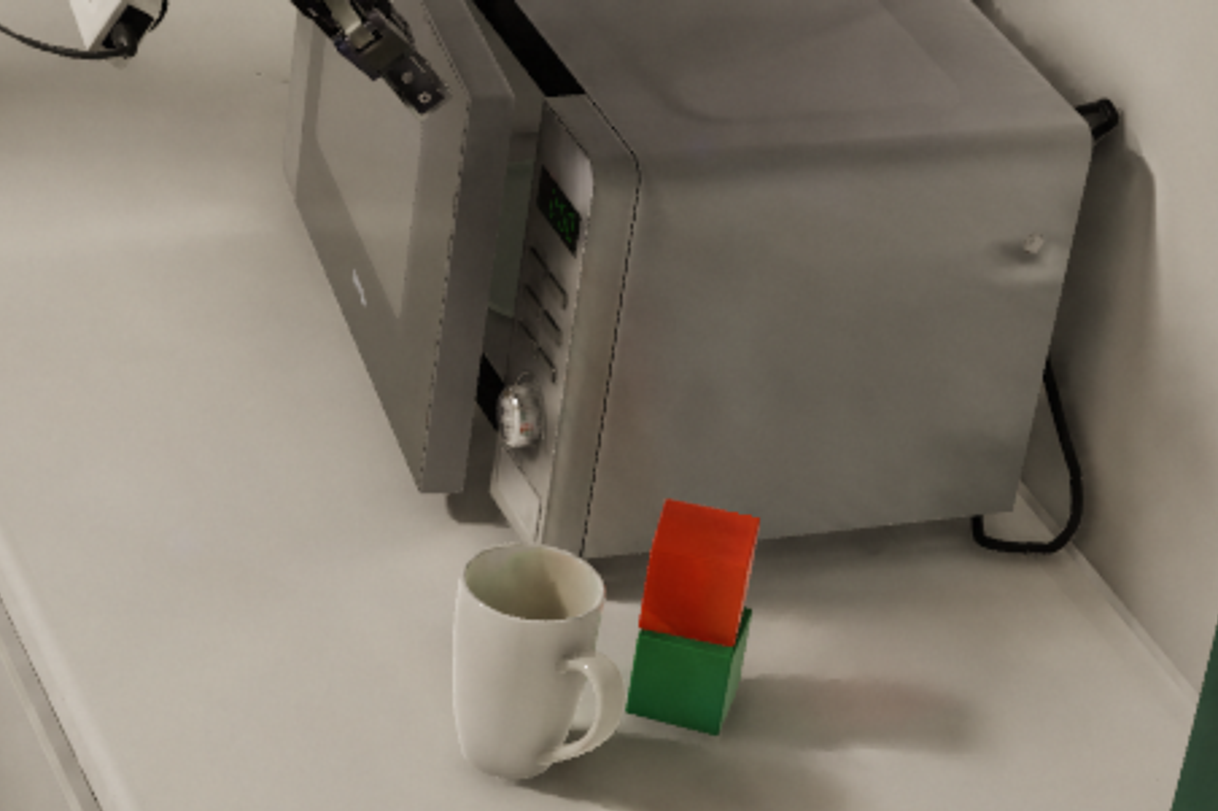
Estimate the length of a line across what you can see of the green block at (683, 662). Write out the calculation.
Real span: about 5.6 cm
Edges: (636, 653), (740, 673)
Span in the image = sqrt((740 - 636)^2 + (673 - 653)^2) = 106 px
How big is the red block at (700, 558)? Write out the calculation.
Real span: about 6.8 cm
Edges: (685, 638), (711, 506)
Span in the image = sqrt((711 - 685)^2 + (638 - 506)^2) = 135 px
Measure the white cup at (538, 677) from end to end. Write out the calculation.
Real span: about 11.3 cm
Edges: (538, 544), (538, 773)
Span in the image = 773 - 544 = 229 px
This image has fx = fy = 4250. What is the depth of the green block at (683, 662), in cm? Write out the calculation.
Distance from the camera = focal length * real span / span in the image = 4250 * 5.6 / 106 = 224.5 cm
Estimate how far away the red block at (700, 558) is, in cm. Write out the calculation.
Distance from the camera = focal length * real span / span in the image = 4250 * 6.8 / 135 = 214.1 cm
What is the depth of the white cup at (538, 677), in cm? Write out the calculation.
Distance from the camera = focal length * real span / span in the image = 4250 * 11.3 / 229 = 209.7 cm
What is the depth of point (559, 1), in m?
2.244
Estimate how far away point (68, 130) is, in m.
2.587
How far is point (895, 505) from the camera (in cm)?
230.0
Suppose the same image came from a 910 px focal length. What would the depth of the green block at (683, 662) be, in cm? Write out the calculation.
Distance from the camera = focal length * real span / span in the image = 910 * 5.6 / 106 = 48.1 cm
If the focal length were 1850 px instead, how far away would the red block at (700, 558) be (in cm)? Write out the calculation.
Distance from the camera = focal length * real span / span in the image = 1850 * 6.8 / 135 = 93.2 cm
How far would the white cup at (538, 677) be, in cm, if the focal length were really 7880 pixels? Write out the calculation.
Distance from the camera = focal length * real span / span in the image = 7880 * 11.3 / 229 = 388.8 cm
